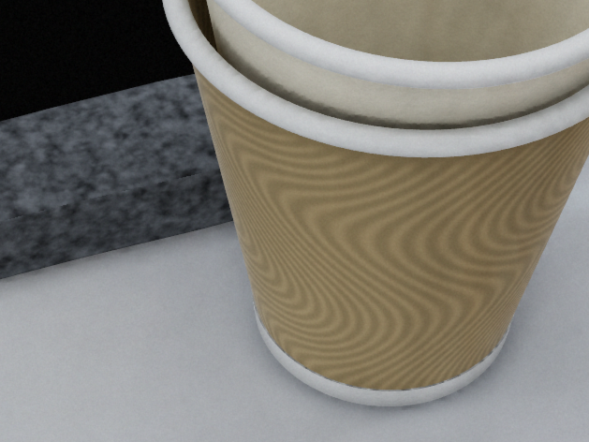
- Which is more close to camera, the spot at (202,205) or the beige paper cup @ (324,217)?
- the beige paper cup @ (324,217)
- Which is more close to camera, the spot at (394,284) or the spot at (160,198)?
- the spot at (394,284)
- Which is more close to camera, the spot at (423,198) or the spot at (415,418)?
- the spot at (423,198)
- Which is more close to camera, the spot at (389,385) or the spot at (317,119)?
- the spot at (317,119)
